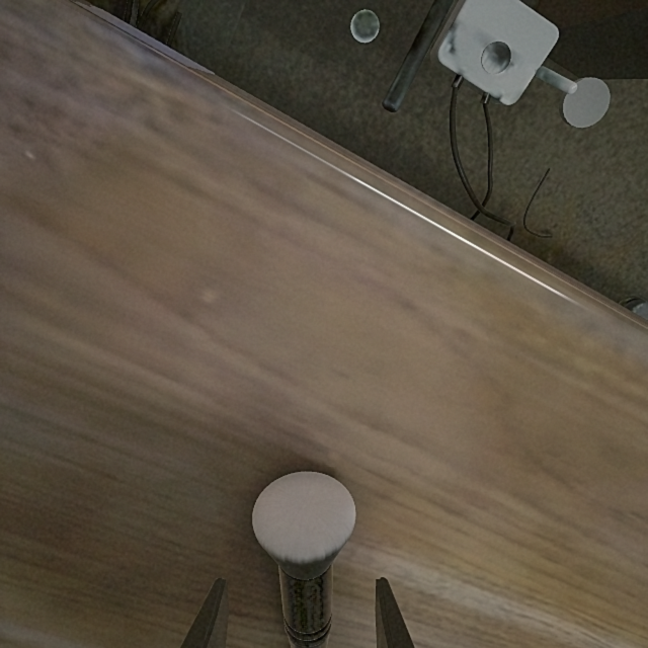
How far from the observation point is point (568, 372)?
5.90 inches

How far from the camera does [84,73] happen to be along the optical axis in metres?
0.116

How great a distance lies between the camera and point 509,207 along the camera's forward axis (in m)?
0.995

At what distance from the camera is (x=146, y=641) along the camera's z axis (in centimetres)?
20.3

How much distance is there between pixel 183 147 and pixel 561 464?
0.486 feet

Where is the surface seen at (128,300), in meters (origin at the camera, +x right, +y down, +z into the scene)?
(-0.054, -0.007, 0.140)

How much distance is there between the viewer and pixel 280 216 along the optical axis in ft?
0.426

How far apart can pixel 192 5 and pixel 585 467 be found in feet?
3.112

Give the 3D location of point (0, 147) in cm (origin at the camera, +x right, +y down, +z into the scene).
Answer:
(-7.8, -4.3, 12.3)

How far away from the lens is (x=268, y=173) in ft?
0.411

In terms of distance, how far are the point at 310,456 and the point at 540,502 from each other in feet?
0.264

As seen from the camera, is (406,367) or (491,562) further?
(491,562)

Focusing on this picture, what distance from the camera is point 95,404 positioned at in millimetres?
154

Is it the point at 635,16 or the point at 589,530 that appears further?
the point at 635,16

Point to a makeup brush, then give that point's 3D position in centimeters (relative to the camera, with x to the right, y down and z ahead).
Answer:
[312, 535], at (-0.3, 6.0, 14.3)

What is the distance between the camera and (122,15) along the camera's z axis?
856 millimetres

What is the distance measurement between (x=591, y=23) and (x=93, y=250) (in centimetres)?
73.8

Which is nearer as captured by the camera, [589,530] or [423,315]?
[423,315]
